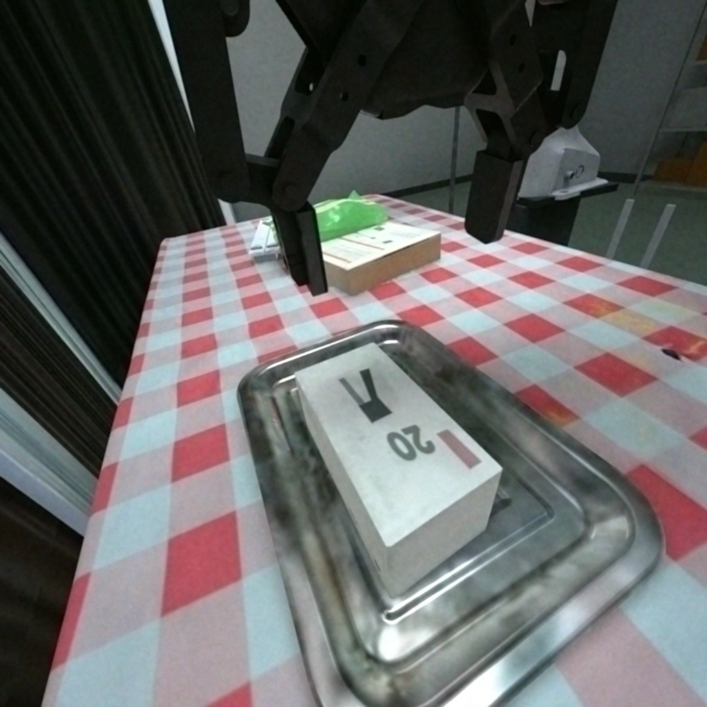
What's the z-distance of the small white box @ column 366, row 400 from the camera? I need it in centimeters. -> approximately 18 centimeters
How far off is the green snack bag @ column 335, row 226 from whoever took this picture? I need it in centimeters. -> approximately 49 centimeters
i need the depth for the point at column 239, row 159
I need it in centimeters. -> approximately 9 centimeters
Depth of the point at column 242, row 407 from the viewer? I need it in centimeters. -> approximately 25 centimeters
